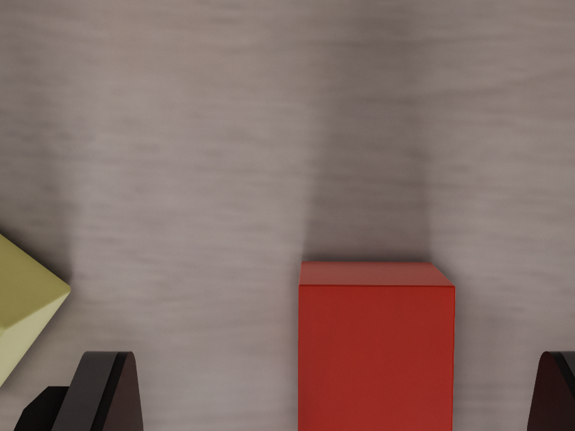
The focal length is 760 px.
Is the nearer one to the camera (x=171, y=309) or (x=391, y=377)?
(x=391, y=377)

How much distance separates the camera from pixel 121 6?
0.17 meters

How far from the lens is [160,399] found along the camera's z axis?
0.585ft

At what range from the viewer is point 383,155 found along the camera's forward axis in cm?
17.2

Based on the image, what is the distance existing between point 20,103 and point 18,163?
14 mm

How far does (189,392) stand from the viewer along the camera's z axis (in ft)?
0.58

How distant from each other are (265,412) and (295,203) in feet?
0.16

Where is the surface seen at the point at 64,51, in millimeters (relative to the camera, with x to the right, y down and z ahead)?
(-51, -37, 172)

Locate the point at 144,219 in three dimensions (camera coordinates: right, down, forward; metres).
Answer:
(-0.033, 0.001, 0.175)

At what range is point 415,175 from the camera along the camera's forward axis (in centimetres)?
17.2

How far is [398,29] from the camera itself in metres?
0.17

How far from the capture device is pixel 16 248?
0.568 ft

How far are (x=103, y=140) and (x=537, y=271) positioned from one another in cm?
10.4

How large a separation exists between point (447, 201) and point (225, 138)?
0.172 feet

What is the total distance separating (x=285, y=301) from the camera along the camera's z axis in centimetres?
17.5

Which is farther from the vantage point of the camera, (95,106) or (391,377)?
(95,106)
